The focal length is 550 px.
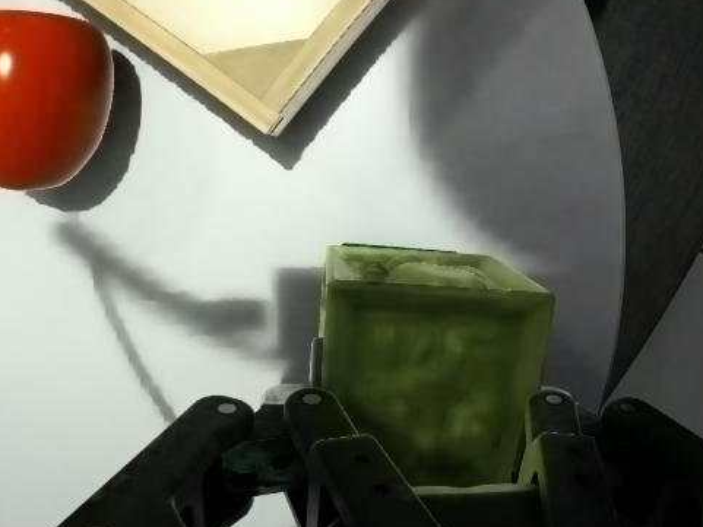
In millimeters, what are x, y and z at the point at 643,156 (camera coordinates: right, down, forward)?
(584, -209, 985)

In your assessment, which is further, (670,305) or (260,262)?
(670,305)

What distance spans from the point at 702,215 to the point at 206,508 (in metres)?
1.203

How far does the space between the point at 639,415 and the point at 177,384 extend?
0.213 m

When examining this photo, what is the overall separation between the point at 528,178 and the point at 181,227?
16.1cm

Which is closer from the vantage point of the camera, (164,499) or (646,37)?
(164,499)

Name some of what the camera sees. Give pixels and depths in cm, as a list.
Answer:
- red apple [54,76]: 16.8 cm

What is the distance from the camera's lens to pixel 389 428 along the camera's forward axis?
0.130 meters

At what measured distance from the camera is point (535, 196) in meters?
0.248

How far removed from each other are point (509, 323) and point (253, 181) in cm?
14.9

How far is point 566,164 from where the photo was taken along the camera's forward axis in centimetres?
24.6

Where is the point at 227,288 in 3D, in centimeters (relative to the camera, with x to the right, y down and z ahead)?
(-5.7, 1.2, 25.1)

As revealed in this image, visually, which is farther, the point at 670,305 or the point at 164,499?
the point at 670,305

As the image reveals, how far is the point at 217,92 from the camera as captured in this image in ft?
0.595

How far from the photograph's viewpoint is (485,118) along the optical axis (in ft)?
0.788

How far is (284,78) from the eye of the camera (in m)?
0.182

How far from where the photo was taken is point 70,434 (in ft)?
0.870

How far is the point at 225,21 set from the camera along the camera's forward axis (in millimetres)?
221
